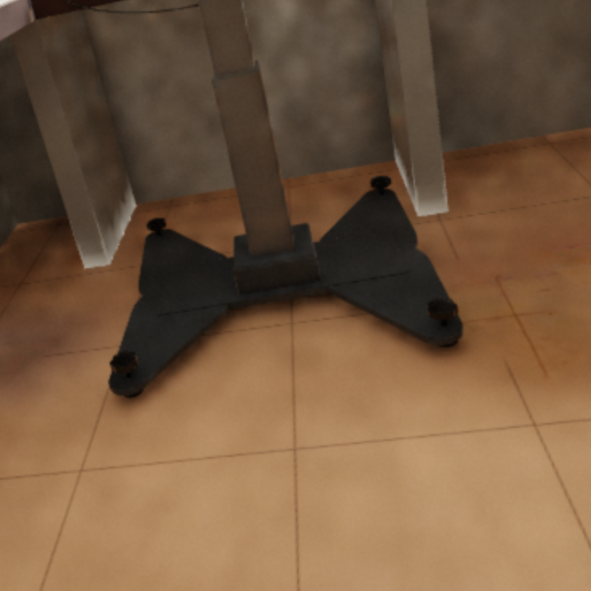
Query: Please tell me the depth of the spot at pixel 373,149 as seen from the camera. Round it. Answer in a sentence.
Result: It's 269 cm away.
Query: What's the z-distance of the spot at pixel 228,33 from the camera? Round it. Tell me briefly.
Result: 166 cm or so.
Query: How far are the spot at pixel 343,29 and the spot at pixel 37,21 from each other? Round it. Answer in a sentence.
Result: It's about 104 cm.
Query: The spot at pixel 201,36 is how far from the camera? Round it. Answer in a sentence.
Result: I'd say 246 cm.
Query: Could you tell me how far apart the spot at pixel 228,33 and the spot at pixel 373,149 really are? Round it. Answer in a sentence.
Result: I get 112 cm.
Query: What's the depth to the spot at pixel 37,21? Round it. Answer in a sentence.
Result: Its depth is about 197 cm.
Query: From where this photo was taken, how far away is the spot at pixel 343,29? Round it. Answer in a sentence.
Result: Its depth is about 246 cm.
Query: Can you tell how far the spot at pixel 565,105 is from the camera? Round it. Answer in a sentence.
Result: It's 262 cm away.
